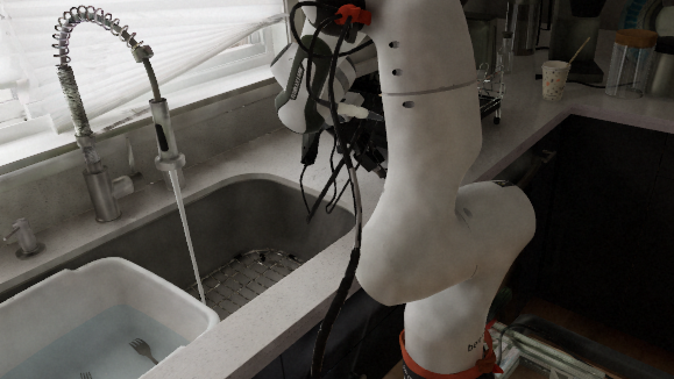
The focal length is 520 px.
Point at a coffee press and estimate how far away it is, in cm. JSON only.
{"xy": [523, 9], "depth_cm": 210.3}
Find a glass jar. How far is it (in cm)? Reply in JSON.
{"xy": [643, 47], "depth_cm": 160.2}
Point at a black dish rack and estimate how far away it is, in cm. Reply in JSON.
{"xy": [496, 105], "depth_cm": 150.4}
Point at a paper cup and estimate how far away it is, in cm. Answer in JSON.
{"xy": [557, 72], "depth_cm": 165.0}
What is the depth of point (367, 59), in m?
1.82
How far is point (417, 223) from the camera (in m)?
0.58
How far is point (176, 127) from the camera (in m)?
1.28
